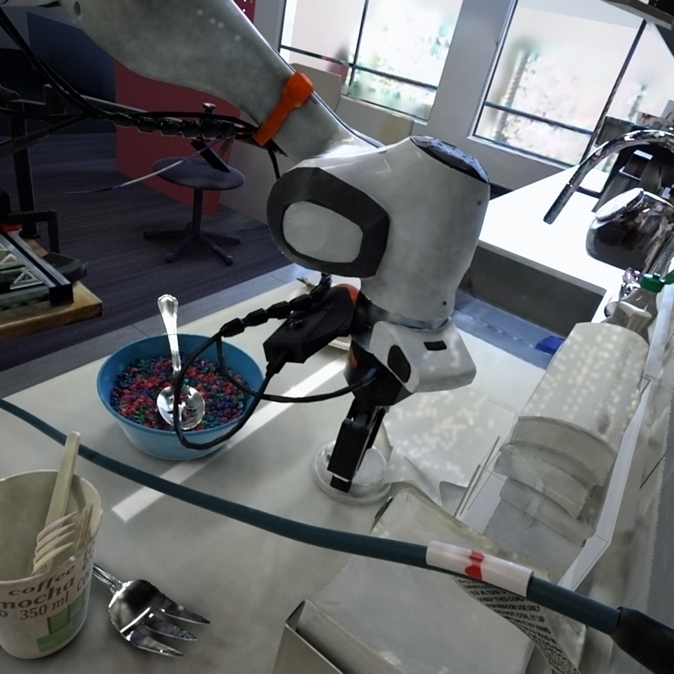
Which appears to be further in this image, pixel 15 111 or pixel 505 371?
pixel 505 371

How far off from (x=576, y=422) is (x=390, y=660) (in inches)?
9.22

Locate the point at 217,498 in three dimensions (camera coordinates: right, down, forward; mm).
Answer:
(-68, 92, 291)

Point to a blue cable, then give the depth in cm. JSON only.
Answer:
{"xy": [563, 598], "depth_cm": 17.0}

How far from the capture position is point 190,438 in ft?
1.643

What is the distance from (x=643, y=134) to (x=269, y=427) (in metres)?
0.847

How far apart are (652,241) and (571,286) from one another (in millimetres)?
272

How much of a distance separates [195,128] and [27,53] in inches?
5.37

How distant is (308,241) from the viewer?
413 mm

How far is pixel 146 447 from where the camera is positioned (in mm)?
529

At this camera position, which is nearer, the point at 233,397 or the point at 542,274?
the point at 233,397

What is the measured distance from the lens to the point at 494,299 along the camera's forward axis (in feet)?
4.861

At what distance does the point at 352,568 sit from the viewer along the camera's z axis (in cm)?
34.6

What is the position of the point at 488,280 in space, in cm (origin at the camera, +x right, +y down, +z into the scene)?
(43.8, -16.3, 147.2)

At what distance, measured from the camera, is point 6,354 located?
75.88 inches

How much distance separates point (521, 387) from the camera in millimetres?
817

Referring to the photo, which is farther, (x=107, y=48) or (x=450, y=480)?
(x=450, y=480)

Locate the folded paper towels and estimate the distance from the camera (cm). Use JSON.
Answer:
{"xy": [595, 372], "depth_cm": 48.7}

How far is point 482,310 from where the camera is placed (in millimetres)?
1439
